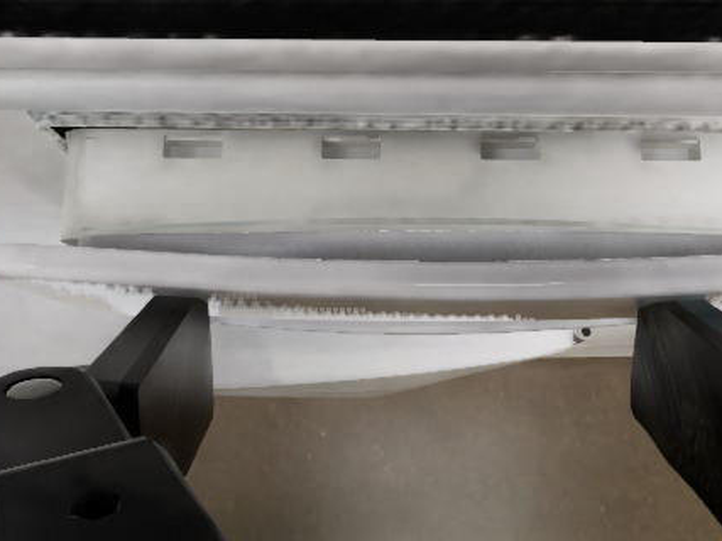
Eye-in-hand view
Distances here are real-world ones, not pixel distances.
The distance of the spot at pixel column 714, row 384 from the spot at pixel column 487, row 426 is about 88.2 cm.
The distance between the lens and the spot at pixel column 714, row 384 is 9.0 cm.
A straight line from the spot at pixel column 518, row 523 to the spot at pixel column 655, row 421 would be 88.4 cm long.
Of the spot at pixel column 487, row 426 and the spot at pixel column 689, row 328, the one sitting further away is the spot at pixel column 487, row 426.
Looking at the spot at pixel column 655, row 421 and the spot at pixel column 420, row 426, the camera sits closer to the spot at pixel column 655, row 421.
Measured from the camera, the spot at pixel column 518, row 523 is 92.4 cm away.
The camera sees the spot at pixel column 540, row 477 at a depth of 93.3 cm.
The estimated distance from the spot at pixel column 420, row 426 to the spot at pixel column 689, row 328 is 87.0 cm.
